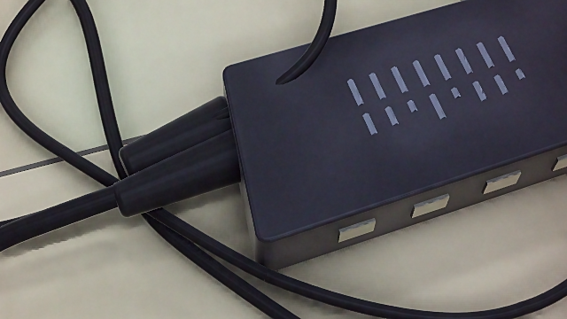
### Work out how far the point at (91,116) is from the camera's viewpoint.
Close to 310 mm.

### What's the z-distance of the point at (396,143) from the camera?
Around 281 mm.

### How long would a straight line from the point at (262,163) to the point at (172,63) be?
It's about 60 mm.

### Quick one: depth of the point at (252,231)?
Estimated at 276 mm.

